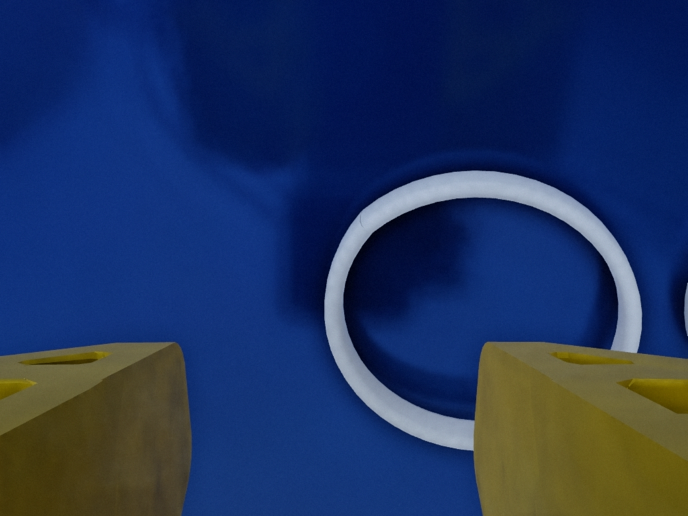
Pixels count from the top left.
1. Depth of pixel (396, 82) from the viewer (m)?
about 0.097 metres
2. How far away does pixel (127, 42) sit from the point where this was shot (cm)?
about 9.6 centimetres
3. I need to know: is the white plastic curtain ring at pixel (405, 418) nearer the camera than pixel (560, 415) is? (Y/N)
N
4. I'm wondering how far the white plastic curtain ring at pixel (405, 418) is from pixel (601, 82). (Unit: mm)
about 55 millimetres
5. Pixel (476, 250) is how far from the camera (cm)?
about 10.8 centimetres
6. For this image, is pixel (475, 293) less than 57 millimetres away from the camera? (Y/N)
N
